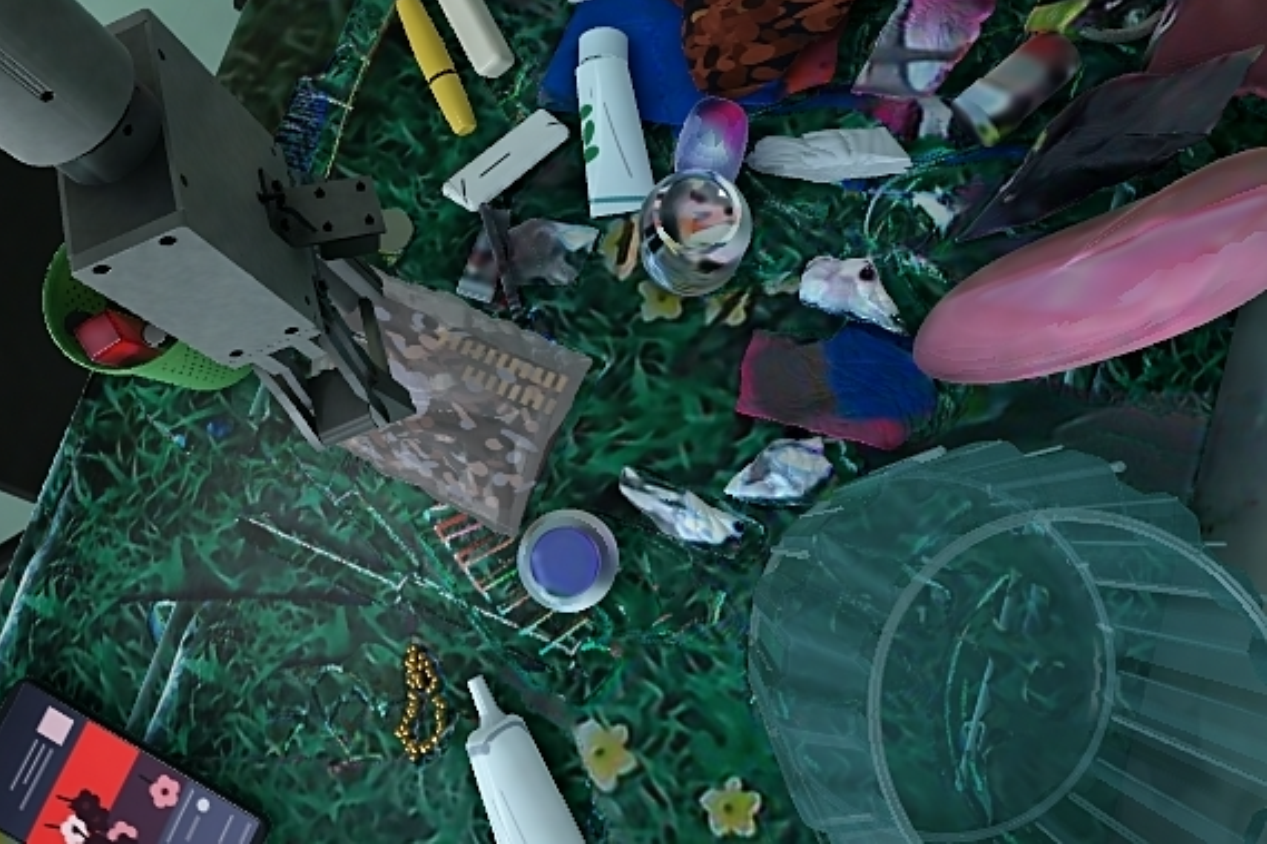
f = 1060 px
From the image, the width of the crumpled wrapper near (811, 475) is estimated at 1.4 in.
The object referred to as the crumpled wrapper near (811, 475) is roughly 2.1 in long.
Between the crumpled wrapper near (811, 475) and the white tube near (508, 796), the distance is 8.9 in.
